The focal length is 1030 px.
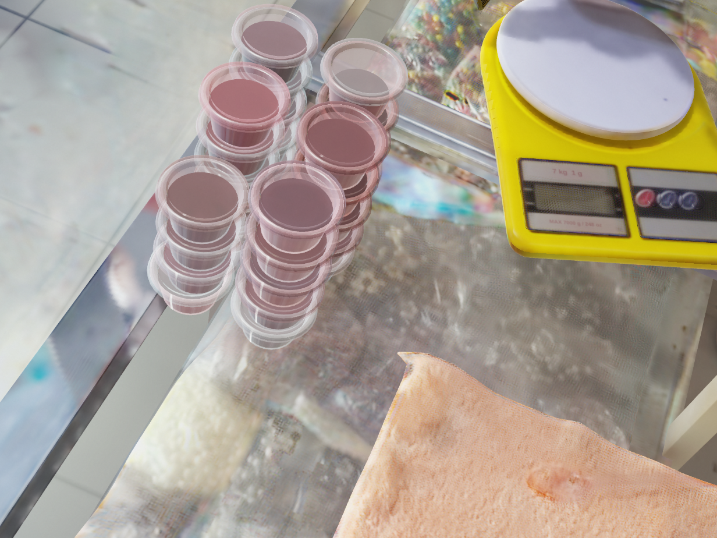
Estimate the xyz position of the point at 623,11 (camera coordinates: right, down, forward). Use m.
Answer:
(0.197, -0.192, 0.763)

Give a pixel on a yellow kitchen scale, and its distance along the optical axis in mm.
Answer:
(614,152), 690 mm

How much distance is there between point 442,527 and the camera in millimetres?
530

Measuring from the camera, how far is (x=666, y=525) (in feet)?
1.821

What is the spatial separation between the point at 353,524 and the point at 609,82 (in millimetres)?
366

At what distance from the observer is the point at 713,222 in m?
0.675

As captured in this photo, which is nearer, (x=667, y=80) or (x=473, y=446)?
(x=473, y=446)

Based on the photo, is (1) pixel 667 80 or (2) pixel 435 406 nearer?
(2) pixel 435 406

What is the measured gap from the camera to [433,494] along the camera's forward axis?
0.540m

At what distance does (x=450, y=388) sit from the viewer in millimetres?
578

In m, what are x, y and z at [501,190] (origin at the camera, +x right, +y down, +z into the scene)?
(0.092, -0.050, 0.661)

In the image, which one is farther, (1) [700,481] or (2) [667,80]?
(2) [667,80]

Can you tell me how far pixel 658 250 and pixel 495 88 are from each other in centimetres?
15.7

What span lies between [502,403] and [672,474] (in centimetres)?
10.2

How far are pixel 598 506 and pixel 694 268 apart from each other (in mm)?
195

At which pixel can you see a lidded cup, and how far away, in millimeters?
(362, 148), 522 millimeters

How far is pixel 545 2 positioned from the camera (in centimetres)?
75.0

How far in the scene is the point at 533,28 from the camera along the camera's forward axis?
0.729m

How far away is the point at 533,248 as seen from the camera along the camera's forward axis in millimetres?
642
